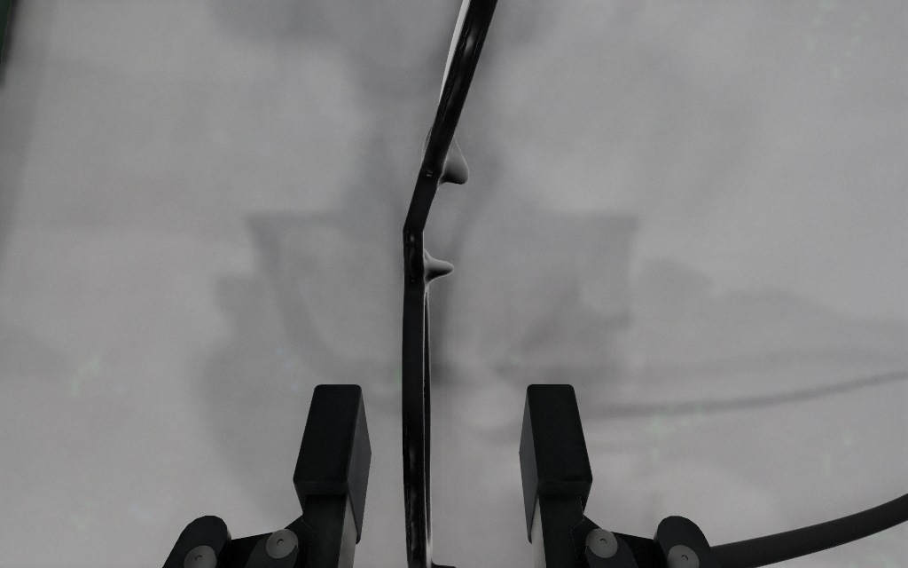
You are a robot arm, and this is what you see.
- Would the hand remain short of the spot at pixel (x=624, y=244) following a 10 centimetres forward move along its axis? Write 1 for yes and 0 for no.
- 0
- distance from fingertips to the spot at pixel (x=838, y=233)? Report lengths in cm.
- 10.8 centimetres
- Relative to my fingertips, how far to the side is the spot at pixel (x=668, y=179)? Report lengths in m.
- Right by 0.051 metres
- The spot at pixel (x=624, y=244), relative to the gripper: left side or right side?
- Right
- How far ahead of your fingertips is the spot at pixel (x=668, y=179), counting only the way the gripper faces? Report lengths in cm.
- 6.1 centimetres
